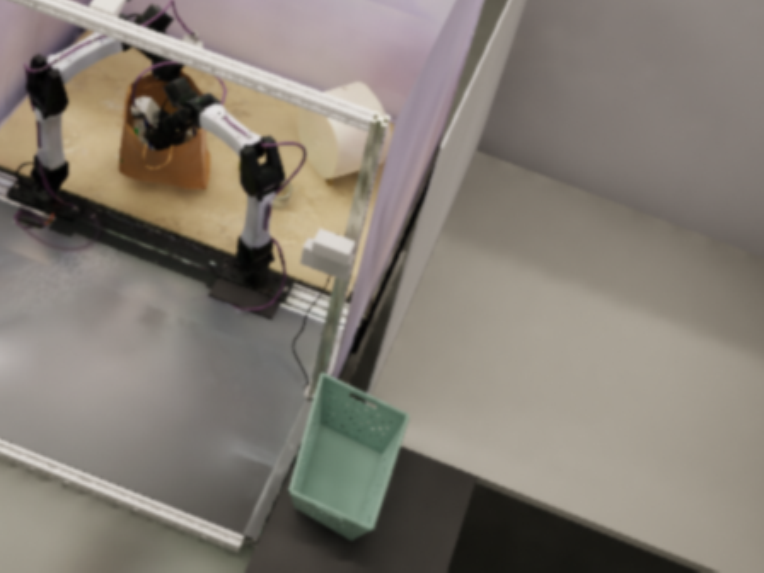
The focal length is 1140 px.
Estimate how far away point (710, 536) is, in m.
2.785
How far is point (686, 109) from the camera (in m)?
3.171
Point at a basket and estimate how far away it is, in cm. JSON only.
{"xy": [355, 473], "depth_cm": 271.4}
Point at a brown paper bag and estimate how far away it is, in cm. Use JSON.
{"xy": [144, 161], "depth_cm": 288.0}
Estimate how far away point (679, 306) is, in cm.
325.9
